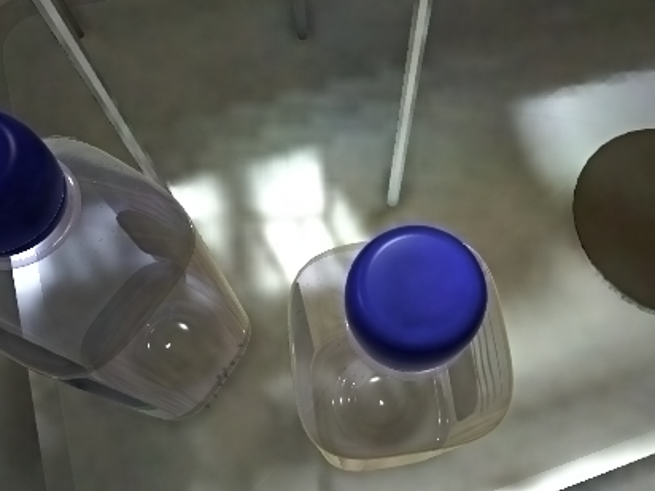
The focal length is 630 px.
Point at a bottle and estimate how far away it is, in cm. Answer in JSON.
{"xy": [78, 321], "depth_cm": 16.3}
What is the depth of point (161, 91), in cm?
34.4
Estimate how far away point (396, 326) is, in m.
0.127
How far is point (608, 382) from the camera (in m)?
0.312
